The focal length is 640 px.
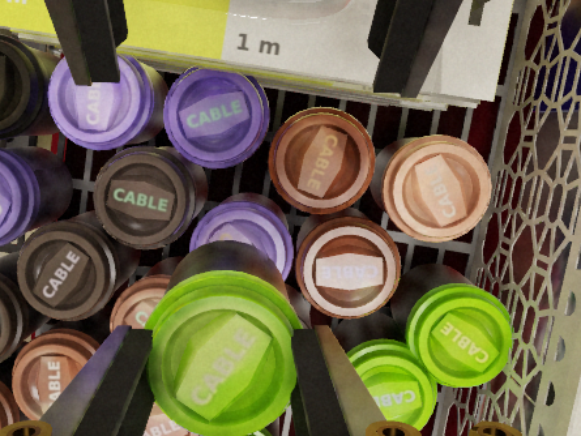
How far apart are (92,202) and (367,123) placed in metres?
0.171

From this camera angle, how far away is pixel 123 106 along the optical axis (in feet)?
0.987

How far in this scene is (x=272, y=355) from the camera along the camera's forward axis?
19.1 centimetres

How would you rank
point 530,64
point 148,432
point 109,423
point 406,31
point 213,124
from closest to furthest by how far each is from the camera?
point 109,423, point 406,31, point 213,124, point 148,432, point 530,64

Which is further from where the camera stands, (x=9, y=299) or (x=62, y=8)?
(x=9, y=299)

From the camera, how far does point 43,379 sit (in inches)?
12.37

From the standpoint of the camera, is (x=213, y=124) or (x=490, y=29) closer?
(x=490, y=29)

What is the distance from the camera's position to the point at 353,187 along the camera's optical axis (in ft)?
0.991

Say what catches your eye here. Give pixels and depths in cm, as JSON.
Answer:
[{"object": "brown tube", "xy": [308, 150], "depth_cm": 30.0}, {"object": "green-lidded canister", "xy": [240, 388], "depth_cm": 18.7}]

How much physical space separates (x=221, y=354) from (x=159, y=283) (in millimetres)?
137

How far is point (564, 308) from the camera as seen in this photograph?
266 millimetres

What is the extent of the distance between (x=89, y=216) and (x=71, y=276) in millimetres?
48

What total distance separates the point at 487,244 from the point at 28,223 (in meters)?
0.271

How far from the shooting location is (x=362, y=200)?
0.380 metres

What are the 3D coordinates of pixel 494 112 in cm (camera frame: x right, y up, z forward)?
(12.2, 6.4, 39.4)

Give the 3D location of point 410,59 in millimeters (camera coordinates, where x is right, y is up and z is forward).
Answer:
(30, 40, 164)

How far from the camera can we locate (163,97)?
34.5cm

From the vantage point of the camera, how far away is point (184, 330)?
0.614ft
